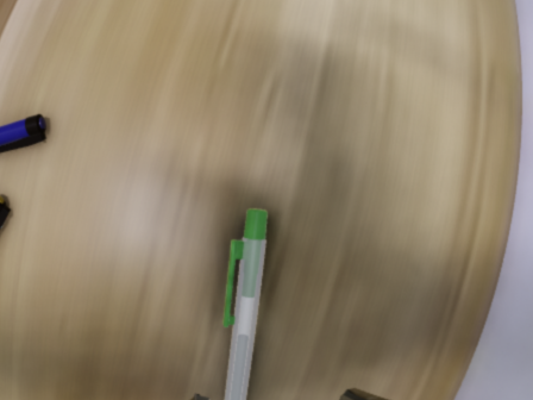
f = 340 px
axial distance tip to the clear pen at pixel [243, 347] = 42mm.
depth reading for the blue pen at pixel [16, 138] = 141mm.
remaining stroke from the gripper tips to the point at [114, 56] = 98mm.
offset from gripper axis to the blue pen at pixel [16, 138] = Left: 119mm; up: 64mm.
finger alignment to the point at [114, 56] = Left: 71mm; up: 99mm.
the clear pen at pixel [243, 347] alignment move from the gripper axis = Left: 9mm; down: 23mm.
